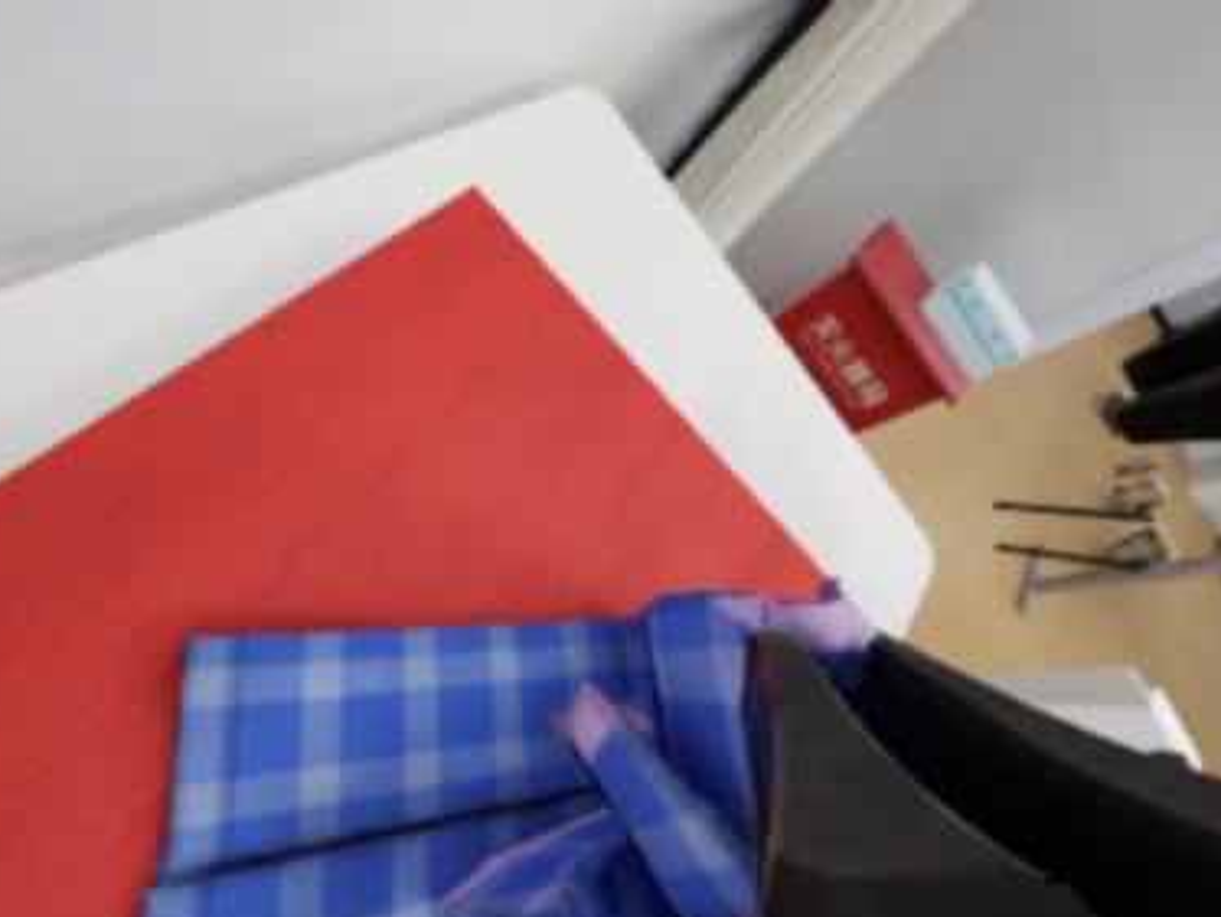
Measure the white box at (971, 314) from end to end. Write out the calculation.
True size: about 18.5 cm
Endpoints: (949, 281), (1003, 361)
Apparent size = sqrt((1003 - 949)^2 + (361 - 281)^2) = 97 px
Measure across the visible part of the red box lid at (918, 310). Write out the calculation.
True size: about 34.7 cm
Endpoints: (868, 238), (969, 384)
Apparent size = sqrt((969 - 868)^2 + (384 - 238)^2) = 178 px
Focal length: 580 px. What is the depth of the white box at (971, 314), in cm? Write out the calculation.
Distance = focal length * true size / apparent size = 580 * 18.5 / 97 = 110.6 cm
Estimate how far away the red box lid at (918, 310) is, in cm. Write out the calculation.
Distance = focal length * true size / apparent size = 580 * 34.7 / 178 = 113.1 cm
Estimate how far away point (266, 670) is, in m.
0.226
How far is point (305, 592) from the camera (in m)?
0.247
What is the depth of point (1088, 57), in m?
0.956
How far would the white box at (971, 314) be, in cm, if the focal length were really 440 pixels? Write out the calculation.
Distance = focal length * true size / apparent size = 440 * 18.5 / 97 = 83.9 cm
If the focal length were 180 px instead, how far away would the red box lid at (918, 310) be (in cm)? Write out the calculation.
Distance = focal length * true size / apparent size = 180 * 34.7 / 178 = 35.1 cm
